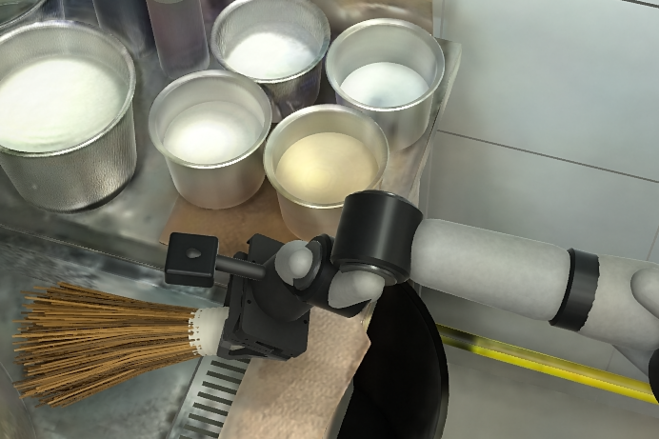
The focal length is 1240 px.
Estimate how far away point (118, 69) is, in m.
1.273
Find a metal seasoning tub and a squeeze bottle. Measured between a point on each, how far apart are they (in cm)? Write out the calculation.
Metal seasoning tub: at (203, 137), depth ≈ 128.1 cm
Squeeze bottle: at (177, 44), depth ≈ 134.4 cm
Difference across the image ≈ 11.1 cm
Depth difference = 134.4 - 128.1 = 6.3 cm
Straight-line distance = √(difference across the image² + depth difference²) = √(11.1² + 6.3²) = 12.8 cm
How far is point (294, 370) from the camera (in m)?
1.198
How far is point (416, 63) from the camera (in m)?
1.346
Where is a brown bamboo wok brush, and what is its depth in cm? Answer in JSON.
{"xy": [104, 332], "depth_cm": 114.8}
